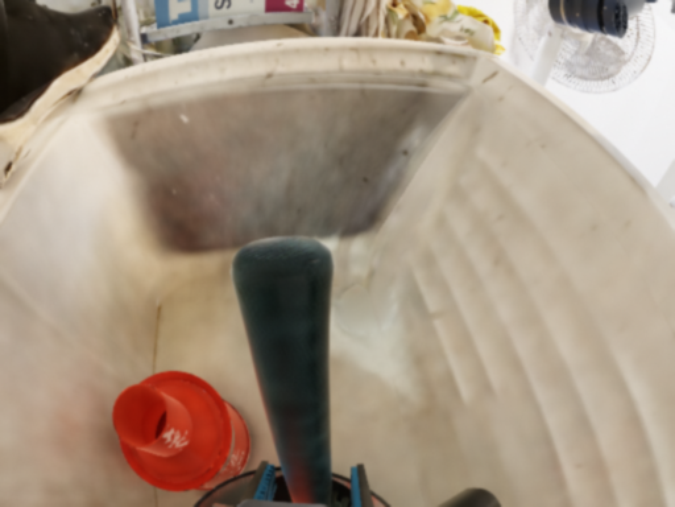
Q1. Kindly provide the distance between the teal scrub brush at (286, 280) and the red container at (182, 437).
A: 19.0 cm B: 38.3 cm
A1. A: 19.0 cm

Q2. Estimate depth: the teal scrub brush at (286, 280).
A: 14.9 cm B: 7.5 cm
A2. B: 7.5 cm

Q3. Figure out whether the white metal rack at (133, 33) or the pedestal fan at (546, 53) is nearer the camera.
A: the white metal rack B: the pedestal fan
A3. A: the white metal rack

